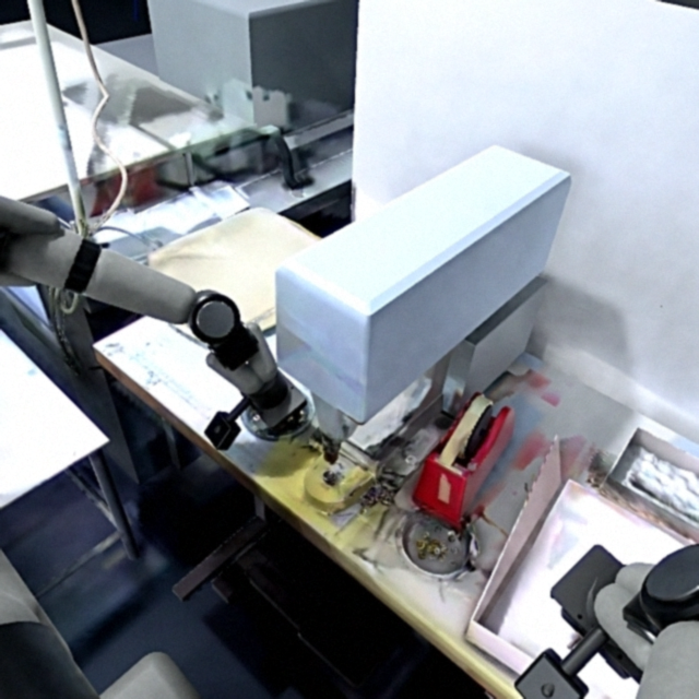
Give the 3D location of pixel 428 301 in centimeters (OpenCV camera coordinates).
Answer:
(8.4, -5.0, 62.5)

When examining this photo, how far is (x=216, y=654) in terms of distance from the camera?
1.362 meters

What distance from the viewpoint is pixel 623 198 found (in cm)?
84.7

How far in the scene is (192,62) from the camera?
1494 mm

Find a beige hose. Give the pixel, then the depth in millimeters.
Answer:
(119, 198), 1111 millimeters

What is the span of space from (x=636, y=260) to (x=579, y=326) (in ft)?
0.497

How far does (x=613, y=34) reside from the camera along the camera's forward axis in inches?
29.95

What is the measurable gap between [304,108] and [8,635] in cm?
150.6

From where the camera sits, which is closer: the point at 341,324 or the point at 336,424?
the point at 341,324

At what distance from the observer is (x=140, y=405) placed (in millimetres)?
1515

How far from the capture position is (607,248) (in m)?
0.895

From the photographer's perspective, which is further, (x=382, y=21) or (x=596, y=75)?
(x=382, y=21)

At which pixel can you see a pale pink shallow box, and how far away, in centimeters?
(549, 478), 84.6 centimeters

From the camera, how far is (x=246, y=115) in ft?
4.775

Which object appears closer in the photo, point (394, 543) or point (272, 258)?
point (394, 543)

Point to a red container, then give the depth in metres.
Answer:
(473, 459), 0.800 metres

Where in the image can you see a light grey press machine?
(395,374)

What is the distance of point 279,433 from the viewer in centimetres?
91.3

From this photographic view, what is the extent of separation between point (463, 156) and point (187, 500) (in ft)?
3.908

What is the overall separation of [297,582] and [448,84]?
3.917 ft

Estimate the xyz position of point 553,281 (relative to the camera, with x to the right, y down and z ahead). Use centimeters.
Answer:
(33.9, -11.4, 98.1)
